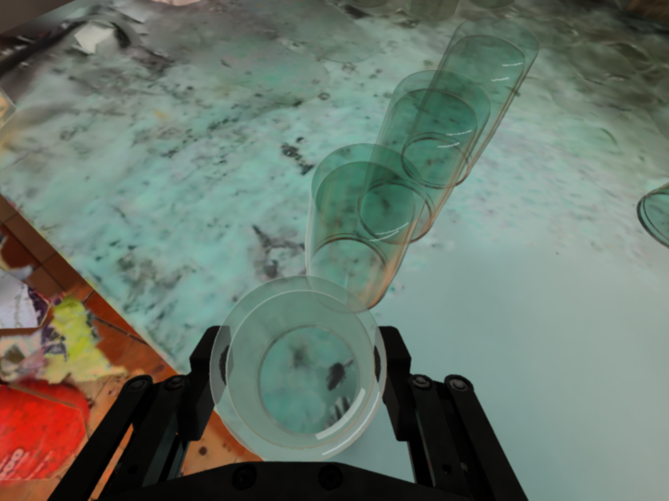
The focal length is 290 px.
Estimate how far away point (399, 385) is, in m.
0.085
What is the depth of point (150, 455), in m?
0.062
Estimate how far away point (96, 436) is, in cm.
6.7
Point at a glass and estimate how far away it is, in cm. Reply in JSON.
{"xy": [273, 396], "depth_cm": 7.9}
